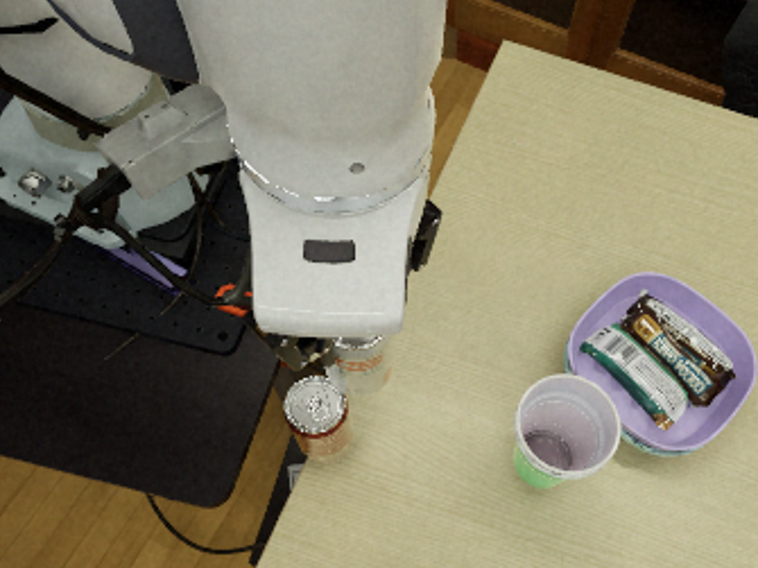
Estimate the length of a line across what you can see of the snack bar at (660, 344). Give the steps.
True size ≈ 12.5 cm
Edges: (631, 314), (712, 400)
Apparent size = √((712 − 631)² + (400 − 314)²) = 118 px
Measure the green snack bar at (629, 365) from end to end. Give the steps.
True size ≈ 12.5 cm
Edges: (595, 333), (681, 415)
Apparent size = √((681 − 595)² + (415 − 333)²) = 119 px
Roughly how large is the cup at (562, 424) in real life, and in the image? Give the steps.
True size ≈ 9.7 cm
Edges: (516, 424), (619, 424)
Apparent size = 619 − 516 = 103 px
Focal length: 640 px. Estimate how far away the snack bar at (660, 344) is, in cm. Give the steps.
Depth = focal length × true size ÷ apparent size = 640 × 12.5 ÷ 118 = 67.8 cm
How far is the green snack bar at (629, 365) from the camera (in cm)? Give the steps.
Depth = focal length × true size ÷ apparent size = 640 × 12.5 ÷ 119 = 67.2 cm
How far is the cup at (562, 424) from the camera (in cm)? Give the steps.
Depth = focal length × true size ÷ apparent size = 640 × 9.7 ÷ 103 = 60.3 cm
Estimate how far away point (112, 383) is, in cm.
64.4
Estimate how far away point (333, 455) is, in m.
0.637
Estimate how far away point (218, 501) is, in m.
0.608
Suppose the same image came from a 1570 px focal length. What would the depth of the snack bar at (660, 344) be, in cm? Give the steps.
Depth = focal length × true size ÷ apparent size = 1570 × 12.5 ÷ 118 = 166.3 cm
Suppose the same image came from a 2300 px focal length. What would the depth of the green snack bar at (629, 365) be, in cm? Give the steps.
Depth = focal length × true size ÷ apparent size = 2300 × 12.5 ÷ 119 = 241.6 cm
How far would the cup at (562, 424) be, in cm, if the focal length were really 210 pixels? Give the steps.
Depth = focal length × true size ÷ apparent size = 210 × 9.7 ÷ 103 = 19.8 cm
